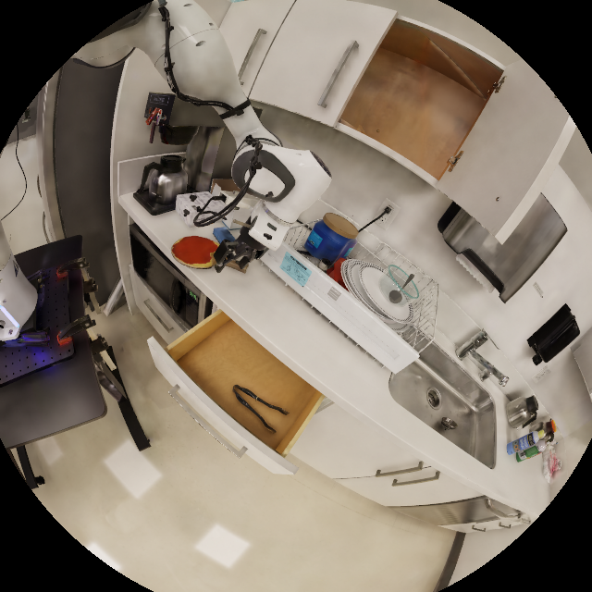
**Question:** From where this photo was taken, how far away is the blue tub at <317, 238>? Give it in centimeters.
**Answer:** Seen from the camera, the blue tub at <317, 238> lies at a depth of 81.5 cm.

**Question:** Tell me the distance between the camera and the dish rack at <361, 316>. Give it in centimeters.
**Answer:** From where the picture was taken, the dish rack at <361, 316> is about 56.2 cm away.

**Question:** In the actual world, the dish rack at <361, 316> is how far from the blue tub at <317, 238>? Give it in centimeters.
**Answer:** Measured point to point, the dish rack at <361, 316> and the blue tub at <317, 238> are 37.8 cm apart.

**Question:** More than 32 cm between the camera and point <159, 474>?
**Answer:** yep

**Question:** Along the viewing direction, how far away is point <322, 197>? Give it in centimeters.
**Answer:** From the lens, point <322, 197> is about 94.6 cm away.

**Question:** Report the depth value at the cabinet door at <313, 74>. Give it in centimeters.
**Answer:** The camera's distance to the cabinet door at <313, 74> comes out to 42.6 cm.

**Question:** Quick one: depth of point <498, 222>? Give it in centimeters.
**Answer:** The distance between the lens and point <498, 222> is 20.1 cm.

